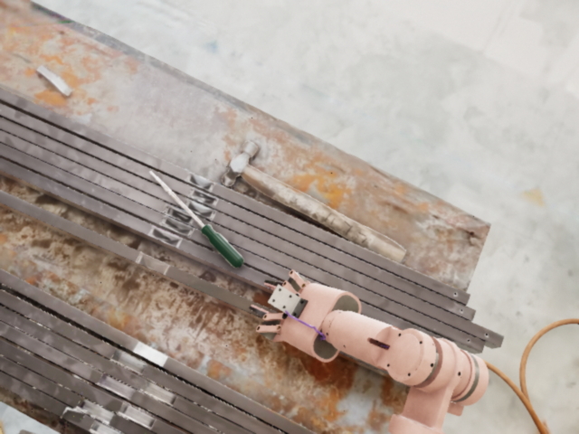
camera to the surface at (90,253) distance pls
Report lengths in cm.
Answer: 104.8 centimeters
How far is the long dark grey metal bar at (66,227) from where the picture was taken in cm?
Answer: 101.5 centimeters
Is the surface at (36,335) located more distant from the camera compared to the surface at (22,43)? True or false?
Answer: false
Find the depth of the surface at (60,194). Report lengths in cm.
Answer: 103.1 centimeters
